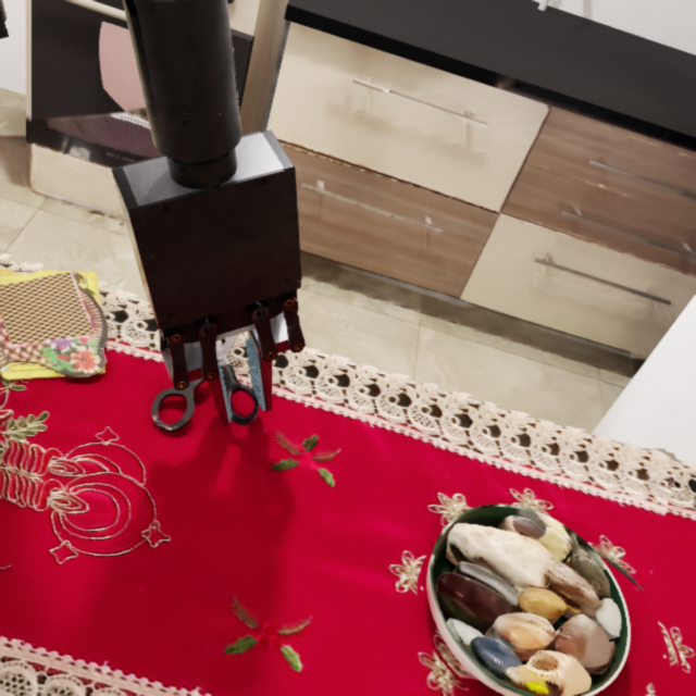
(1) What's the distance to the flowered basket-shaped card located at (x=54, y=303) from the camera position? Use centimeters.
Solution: 64.3 cm
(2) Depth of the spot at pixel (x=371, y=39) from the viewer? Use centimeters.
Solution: 193.3 cm
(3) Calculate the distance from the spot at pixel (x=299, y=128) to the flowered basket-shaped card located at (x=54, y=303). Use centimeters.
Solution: 160.0 cm
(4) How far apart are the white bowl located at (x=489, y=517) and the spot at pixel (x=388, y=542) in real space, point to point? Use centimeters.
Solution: 8.0 cm
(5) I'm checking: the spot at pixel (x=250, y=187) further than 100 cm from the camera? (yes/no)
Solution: no
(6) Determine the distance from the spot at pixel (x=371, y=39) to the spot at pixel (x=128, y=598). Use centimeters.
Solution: 170.4 cm
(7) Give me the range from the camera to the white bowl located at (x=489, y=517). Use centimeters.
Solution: 59.5 cm
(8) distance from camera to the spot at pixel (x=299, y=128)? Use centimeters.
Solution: 214.3 cm
